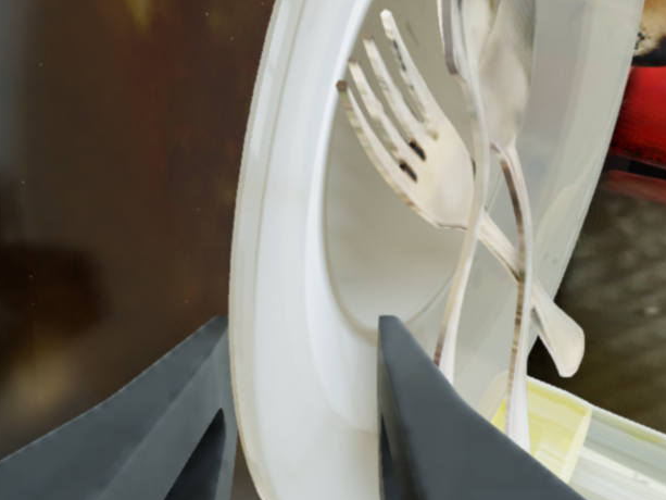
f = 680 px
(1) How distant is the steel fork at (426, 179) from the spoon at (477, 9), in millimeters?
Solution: 41 millimeters
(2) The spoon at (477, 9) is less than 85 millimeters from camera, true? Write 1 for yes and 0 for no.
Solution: 0
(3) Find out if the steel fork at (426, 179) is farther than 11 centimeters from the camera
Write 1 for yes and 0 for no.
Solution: 1
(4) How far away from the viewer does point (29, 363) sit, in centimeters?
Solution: 9.7 centimeters
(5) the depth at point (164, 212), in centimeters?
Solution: 11.0 centimeters
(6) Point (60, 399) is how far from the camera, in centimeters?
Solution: 10.4 centimeters
